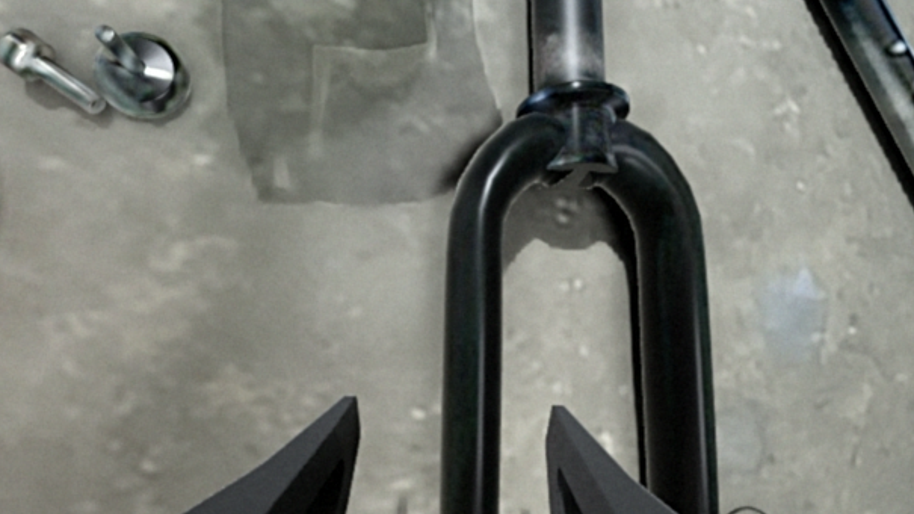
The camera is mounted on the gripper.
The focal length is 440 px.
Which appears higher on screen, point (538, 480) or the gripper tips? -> The gripper tips.
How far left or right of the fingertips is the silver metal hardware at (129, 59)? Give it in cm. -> Left by 12.0 cm.
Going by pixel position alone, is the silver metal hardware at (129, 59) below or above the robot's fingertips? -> Above.
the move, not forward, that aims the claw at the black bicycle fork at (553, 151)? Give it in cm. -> Right by 3.5 cm and up by 4.4 cm.
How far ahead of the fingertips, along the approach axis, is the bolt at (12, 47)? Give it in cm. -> 9.4 cm.
